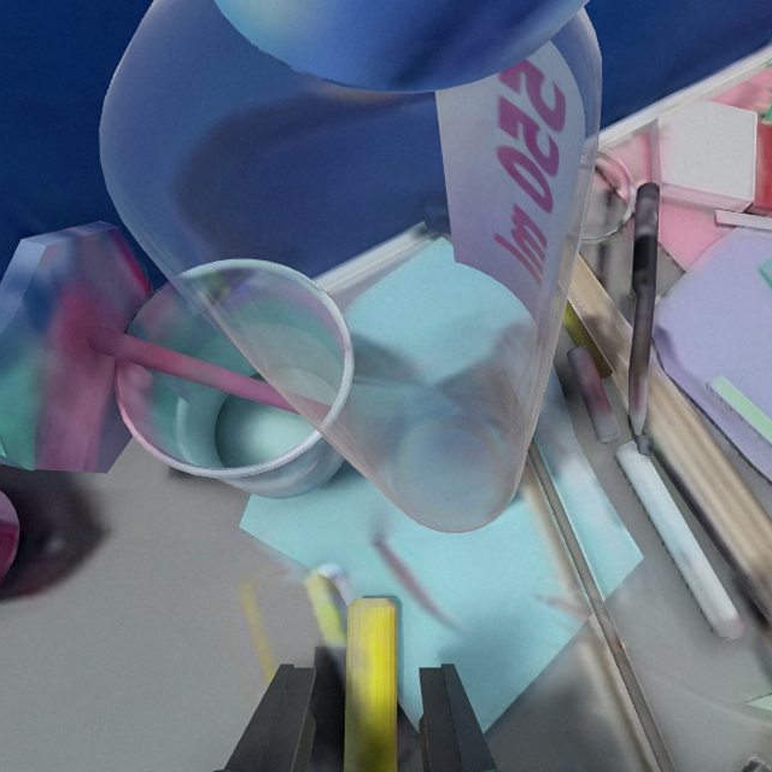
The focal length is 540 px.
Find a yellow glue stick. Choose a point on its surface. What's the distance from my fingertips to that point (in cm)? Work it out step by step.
Where the fingertips would meet: at (367, 698), depth ≈ 18.5 cm
Yellow glue stick: at (368, 725), depth ≈ 18.9 cm
Ahead = object depth - fingertip depth = 18.9 - 18.5 = 0.4 cm
Right of the fingertips ≈ 0.0 cm
Down from the fingertips ≈ 1.2 cm
Distance = sqrt(ahead^2 + right^2 + down^2) = sqrt(0.4^2 + 0.0^2 + 1.2^2) = 1.3 cm
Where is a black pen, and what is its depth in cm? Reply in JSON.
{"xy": [648, 198], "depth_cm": 27.4}
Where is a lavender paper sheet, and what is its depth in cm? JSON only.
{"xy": [759, 300], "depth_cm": 26.4}
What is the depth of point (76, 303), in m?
0.14
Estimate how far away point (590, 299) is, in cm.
26.4
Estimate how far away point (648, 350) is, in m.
0.25
